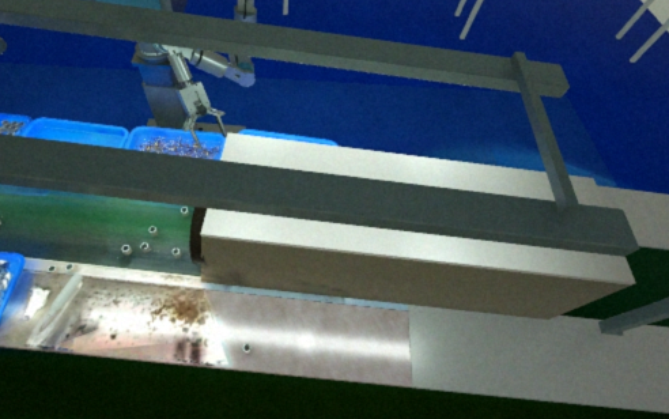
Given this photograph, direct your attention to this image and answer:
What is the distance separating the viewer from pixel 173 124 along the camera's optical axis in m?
1.63

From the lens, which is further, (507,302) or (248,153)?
(507,302)

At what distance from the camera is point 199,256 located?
1.04m

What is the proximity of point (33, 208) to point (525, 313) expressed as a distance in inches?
69.77

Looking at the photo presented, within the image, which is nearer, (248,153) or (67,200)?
(248,153)

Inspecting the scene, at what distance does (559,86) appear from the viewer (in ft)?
3.16

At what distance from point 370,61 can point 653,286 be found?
1.42 m

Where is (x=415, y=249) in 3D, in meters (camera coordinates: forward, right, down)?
(0.987, 0.210, 0.105)

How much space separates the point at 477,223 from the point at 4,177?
2.798ft

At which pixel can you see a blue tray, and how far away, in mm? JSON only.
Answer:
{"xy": [139, 133], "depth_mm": 1478}

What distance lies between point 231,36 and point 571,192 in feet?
2.70

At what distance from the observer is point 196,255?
3.405 ft

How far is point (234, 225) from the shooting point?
0.94m

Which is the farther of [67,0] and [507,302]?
[507,302]

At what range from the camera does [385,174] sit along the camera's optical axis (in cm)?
110.3

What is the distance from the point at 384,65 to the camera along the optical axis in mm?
924

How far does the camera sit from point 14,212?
4.124ft

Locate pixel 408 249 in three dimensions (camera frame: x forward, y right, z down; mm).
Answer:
(984, 191, 105)
